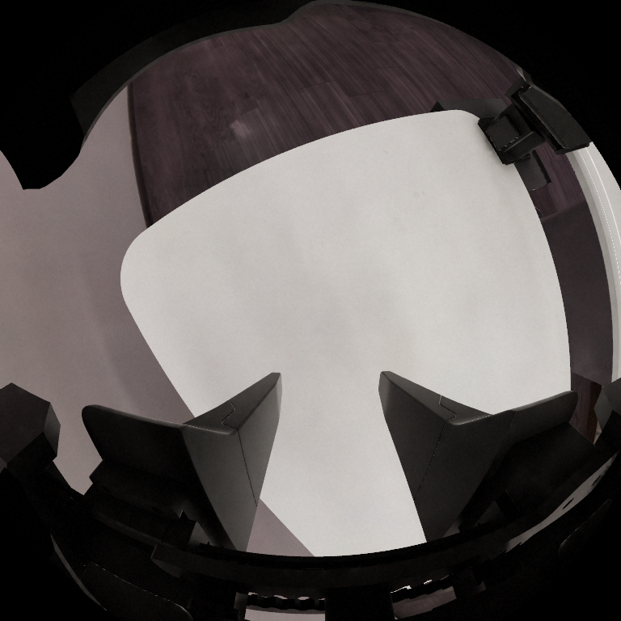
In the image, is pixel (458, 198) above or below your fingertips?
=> Pixel (458, 198) appears above the fingertips in the image.
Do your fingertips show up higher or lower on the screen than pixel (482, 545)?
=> In the frame, the fingertips appear higher than pixel (482, 545).
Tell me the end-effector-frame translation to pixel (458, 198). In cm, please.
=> I'd say 13.5 centimetres to the right, 11.7 centimetres up and 12.3 centimetres forward.
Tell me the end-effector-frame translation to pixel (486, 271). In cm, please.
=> I'd say 16.4 centimetres to the right, 4.7 centimetres up and 11.1 centimetres forward.
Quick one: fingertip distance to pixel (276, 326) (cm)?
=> Around 10.6 centimetres to pixel (276, 326).
